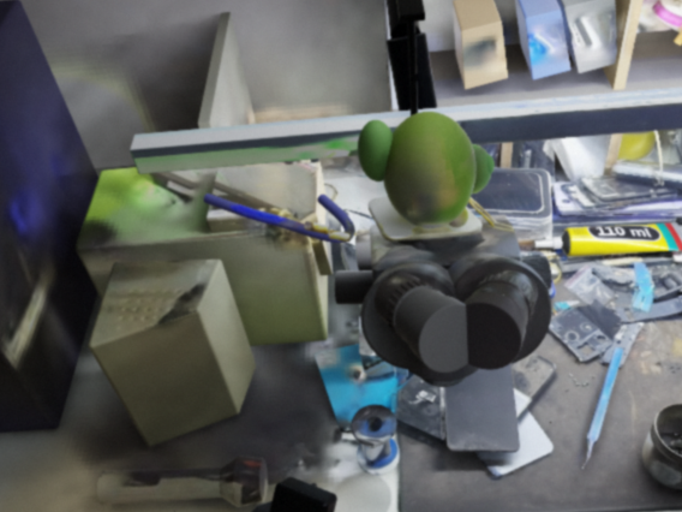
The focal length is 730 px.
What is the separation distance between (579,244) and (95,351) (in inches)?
21.67

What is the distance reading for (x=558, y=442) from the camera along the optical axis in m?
0.721

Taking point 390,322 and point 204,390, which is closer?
point 390,322

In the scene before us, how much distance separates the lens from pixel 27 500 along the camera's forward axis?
0.740 meters

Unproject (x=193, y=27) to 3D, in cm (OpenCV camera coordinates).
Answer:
(-19.2, -29.8, 95.2)

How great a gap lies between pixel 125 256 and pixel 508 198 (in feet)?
1.461

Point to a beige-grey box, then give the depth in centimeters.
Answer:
(202, 345), 68.9 centimeters

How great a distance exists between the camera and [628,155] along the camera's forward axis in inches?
39.43

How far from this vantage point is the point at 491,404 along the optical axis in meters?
0.739

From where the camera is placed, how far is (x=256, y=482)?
26.83 inches

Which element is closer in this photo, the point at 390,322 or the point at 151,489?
the point at 390,322

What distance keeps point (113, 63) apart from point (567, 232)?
63.6 centimetres

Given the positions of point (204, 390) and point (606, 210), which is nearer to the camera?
point (204, 390)

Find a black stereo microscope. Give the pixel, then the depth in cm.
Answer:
[471, 319], 41.6 cm

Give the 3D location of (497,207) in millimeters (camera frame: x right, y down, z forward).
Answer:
(187, -58, 862)

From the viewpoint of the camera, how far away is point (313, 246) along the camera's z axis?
2.457 feet

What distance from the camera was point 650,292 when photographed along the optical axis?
2.721 ft

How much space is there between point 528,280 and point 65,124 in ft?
2.074

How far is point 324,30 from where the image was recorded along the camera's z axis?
37.68 inches
